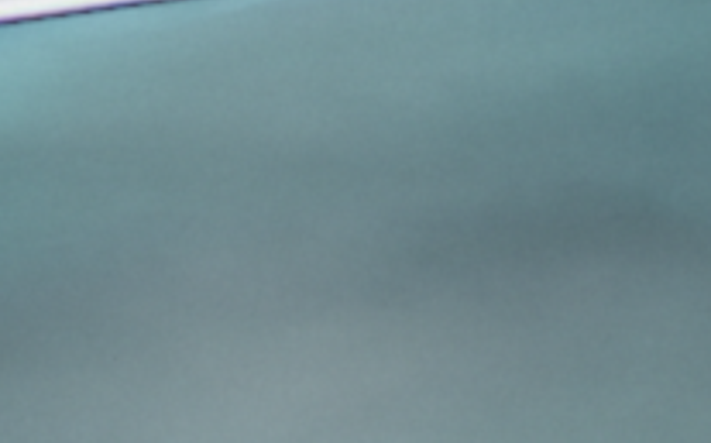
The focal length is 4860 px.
[request] Work out how far the point at column 142, row 60 is from the camera's viewpoint. A rough figure will do. Answer in a sentence.
[reply] The range from the camera to the point at column 142, row 60 is 0.96 m.
[request] How far does the point at column 5, row 283 sit from the point at column 207, row 345? A rough figure will do. Answer in a sentence.
[reply] The straight-line distance between the point at column 207, row 345 and the point at column 5, row 283 is 0.05 m.
[request] Estimate depth: the point at column 5, row 283. A rough figure will do. Answer in a sentence.
[reply] The distance between the camera and the point at column 5, row 283 comes out to 0.87 m.
[request] For the log: distance between the point at column 1, row 173 and the point at column 303, row 36? A rough figure will do. Answer in a sentence.
[reply] The segment joining the point at column 1, row 173 and the point at column 303, row 36 has a length of 0.08 m.
